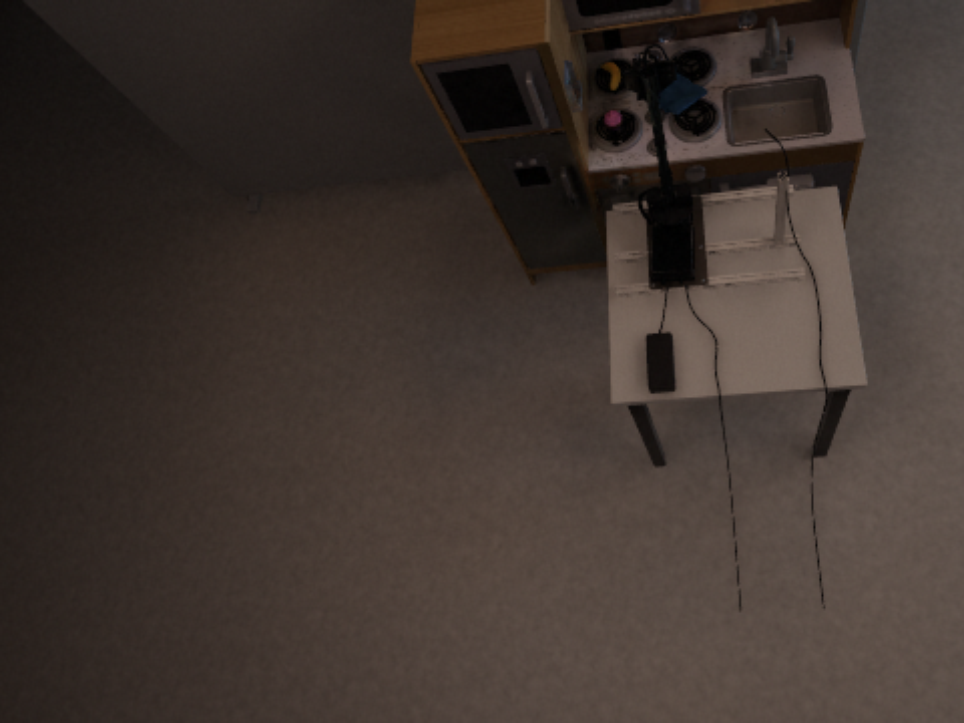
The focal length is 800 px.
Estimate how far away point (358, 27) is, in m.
2.21
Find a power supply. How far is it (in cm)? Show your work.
Position in the image: (661, 364)
Endpoints: (658, 333), (662, 393)
Size in the image = √((662 − 658)² + (393 − 333)²) = 60 px
Real size ≈ 13.5 cm
Distance = focal length × real size ÷ size in the image = 800 × 13.5 ÷ 60 = 180.0 cm
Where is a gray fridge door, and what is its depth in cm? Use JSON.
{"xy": [541, 169], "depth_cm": 213.2}
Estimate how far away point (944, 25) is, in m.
2.76
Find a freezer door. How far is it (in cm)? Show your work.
Position in the image: (511, 81)
Endpoints: (440, 102), (550, 87)
Size in the image = √((550 − 440)² + (102 − 87)²) = 111 px
Real size ≈ 25.2 cm
Distance = focal length × real size ÷ size in the image = 800 × 25.2 ÷ 111 = 181.6 cm
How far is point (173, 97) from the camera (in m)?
2.45
